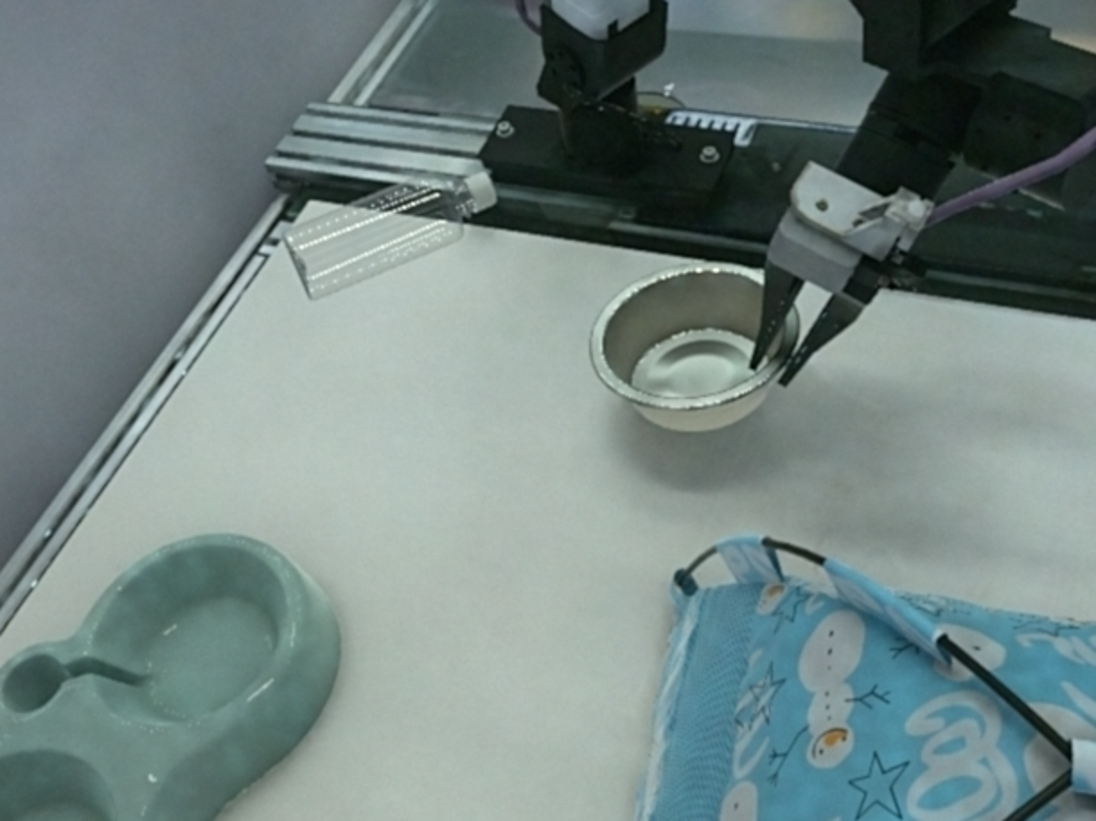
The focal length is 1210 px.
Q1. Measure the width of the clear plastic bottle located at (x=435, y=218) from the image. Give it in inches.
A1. 2.2 inches

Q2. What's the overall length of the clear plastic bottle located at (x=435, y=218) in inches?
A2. 5.9 inches

